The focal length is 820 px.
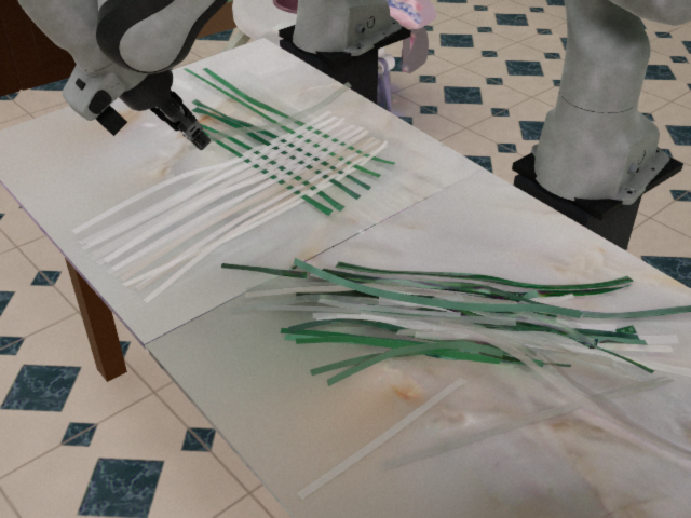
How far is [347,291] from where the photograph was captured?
1.05 metres

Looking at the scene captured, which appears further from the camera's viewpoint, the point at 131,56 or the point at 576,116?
the point at 576,116

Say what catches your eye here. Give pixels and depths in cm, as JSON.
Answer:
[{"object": "translucent plastic strip", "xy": [313, 109], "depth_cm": 127.9}, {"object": "white strip", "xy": [340, 469], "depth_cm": 85.0}, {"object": "green strip", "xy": [465, 308], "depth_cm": 100.1}]

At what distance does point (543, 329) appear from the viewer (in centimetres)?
100.6

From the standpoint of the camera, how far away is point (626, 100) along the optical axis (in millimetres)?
1117

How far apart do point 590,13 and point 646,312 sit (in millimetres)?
399

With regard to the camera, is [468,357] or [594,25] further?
[594,25]

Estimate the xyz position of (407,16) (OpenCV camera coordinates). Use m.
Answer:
(0.159, -0.622, 2.103)

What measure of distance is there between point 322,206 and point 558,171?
1.150 feet

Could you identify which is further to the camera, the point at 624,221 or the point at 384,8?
the point at 384,8

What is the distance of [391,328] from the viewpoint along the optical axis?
100.4 cm

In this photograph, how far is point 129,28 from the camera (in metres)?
0.85

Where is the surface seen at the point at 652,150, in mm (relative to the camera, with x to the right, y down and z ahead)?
(470, -166, 1255)

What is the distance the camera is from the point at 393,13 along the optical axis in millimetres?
2095

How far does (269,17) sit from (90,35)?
127.1cm

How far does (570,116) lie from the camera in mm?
1151

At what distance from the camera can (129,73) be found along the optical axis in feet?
3.29

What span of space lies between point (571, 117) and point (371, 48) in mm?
555
